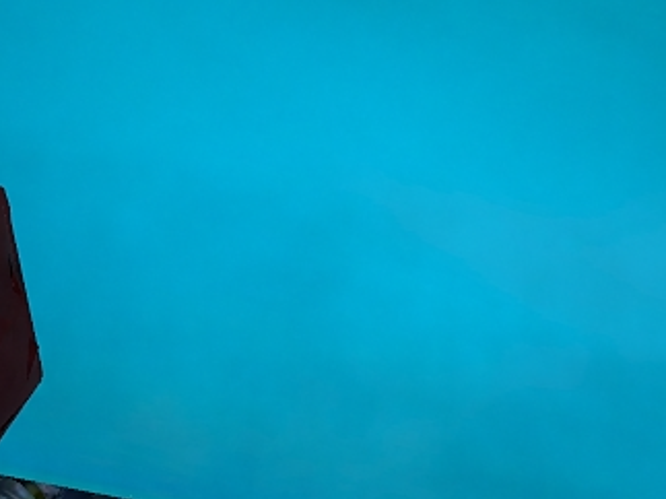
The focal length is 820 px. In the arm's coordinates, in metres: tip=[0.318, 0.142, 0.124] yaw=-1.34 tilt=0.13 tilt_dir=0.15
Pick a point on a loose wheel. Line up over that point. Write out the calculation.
Loose wheel: pixel (15, 497)
Where the gripper would land: (384, 162)
Error right in the image ≈ -0.173 m
Error up in the image ≈ -0.187 m
Image right, in the arm's axes = (cos(yaw), sin(yaw)) = (cos(-1.34), sin(-1.34)) = (0.229, -0.973)
Image up, in the arm's axes = (-sin(yaw), cos(yaw)) = (0.973, 0.229)
Move = error right × image right + error up × image up = -0.173 × (0.229, -0.973) + (-0.187) × (0.973, 0.229) = (-0.222, 0.126) m
Target = tip + move = (0.318, 0.142) + (-0.222, 0.126) = (0.096, 0.268) m
Distance to move = √((-0.222)² + 0.126²) = 0.255 m
Lined up to begin with (within 0.02 m)? 0.255 ≥ 0.02, so no
